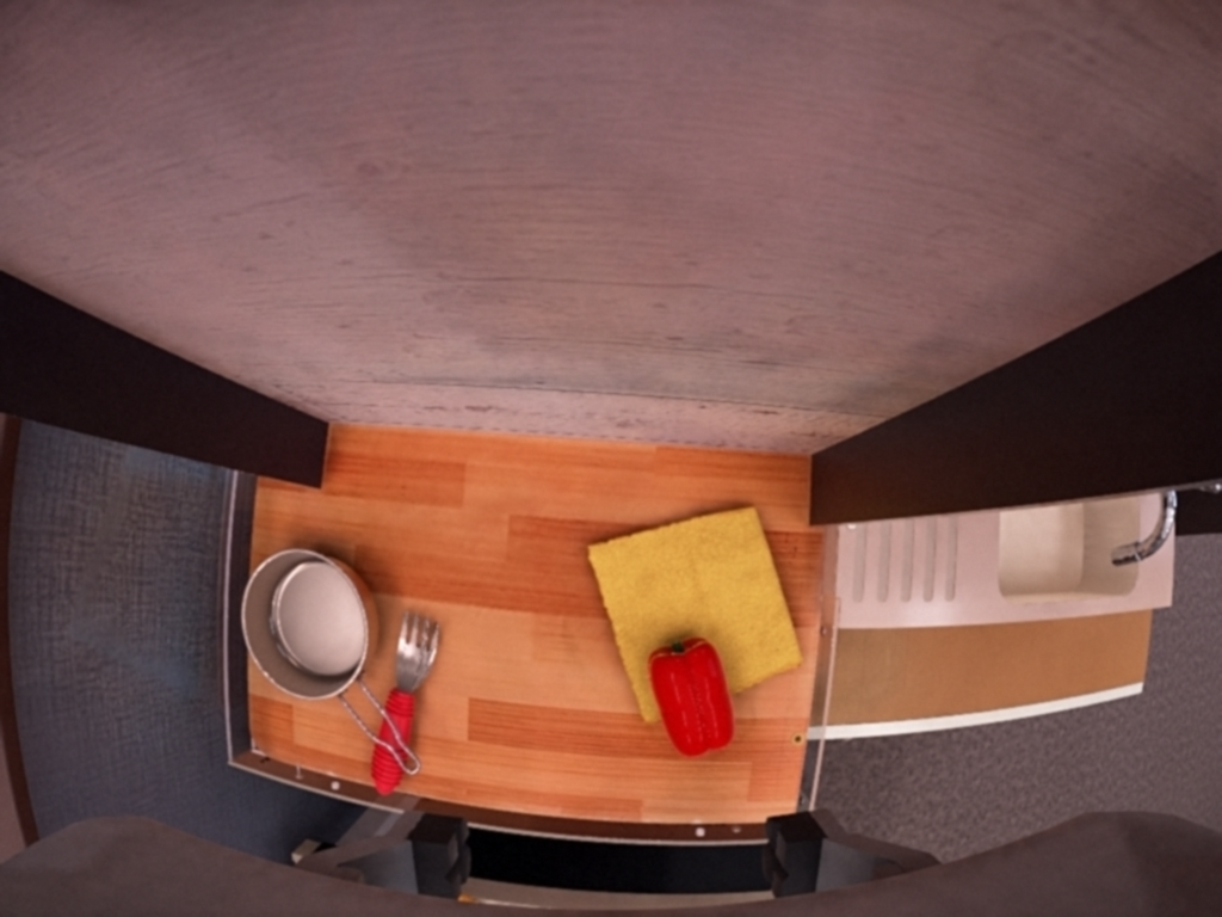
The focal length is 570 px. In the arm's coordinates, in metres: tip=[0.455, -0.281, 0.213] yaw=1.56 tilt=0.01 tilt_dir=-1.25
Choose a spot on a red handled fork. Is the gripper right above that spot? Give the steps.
Red handled fork: at (400, 708)
Going straight down, the gripper lands at: (617, 653)
Offset right in the picture ≈ -0.141 m
Offset up in the picture ≈ -0.042 m
Picture right, in the arm's axes = (cos(yaw), sin(yaw)) = (cos(1.56), sin(1.56)) = (0.011, 1.000)
Picture up, in the arm's axes = (-sin(yaw), cos(yaw)) = (-1.000, 0.011)
Move = offset right * picture right + offset up * picture up = -0.141 * (0.011, 1.000) + (-0.042) * (-1.000, 0.011) = (0.040, -0.141) m
Target = tip + move = (0.455, -0.281) + (0.040, -0.141) = (0.495, -0.422) m
Length of the move = sqrt(0.040^2 + (-0.141)^2) = 0.147 m
Lined up (within 0.02 m)? 0.147 >= 0.02, so no
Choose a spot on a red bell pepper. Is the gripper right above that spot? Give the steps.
Red bell pepper: at (705, 725)
Going straight down, the gripper lands at: (617, 653)
Offset right in the picture ≈ 0.051 m
Offset up in the picture ≈ -0.034 m
Picture right, in the arm's axes = (cos(yaw), sin(yaw)) = (cos(1.56), sin(1.56)) = (0.011, 1.000)
Picture up, in the arm's axes = (-sin(yaw), cos(yaw)) = (-1.000, 0.011)
Move = offset right * picture right + offset up * picture up = 0.051 * (0.011, 1.000) + (-0.034) * (-1.000, 0.011) = (0.035, 0.051) m
Target = tip + move = (0.455, -0.281) + (0.035, 0.051) = (0.490, -0.230) m
Length of the move = sqrt(0.035^2 + 0.051^2) = 0.062 m
Lined up (within 0.02 m)? 0.062 >= 0.02, so no
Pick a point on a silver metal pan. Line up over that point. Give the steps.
Silver metal pan: at (306, 650)
Going straight down, the gripper lands at: (617, 653)
Offset right in the picture ≈ -0.221 m
Offset up in the picture ≈ -0.012 m
Picture right, in the arm's axes = (cos(yaw), sin(yaw)) = (cos(1.56), sin(1.56)) = (0.011, 1.000)
Picture up, in the arm's axes = (-sin(yaw), cos(yaw)) = (-1.000, 0.011)
Move = offset right * picture right + offset up * picture up = -0.221 * (0.011, 1.000) + (-0.012) * (-1.000, 0.011) = (0.010, -0.221) m
Target = tip + move = (0.455, -0.281) + (0.010, -0.221) = (0.465, -0.502) m
Length of the move = sqrt(0.010^2 + (-0.221)^2) = 0.221 m
Lined up before the move (within 0.02 m)? 0.221 >= 0.02, so no
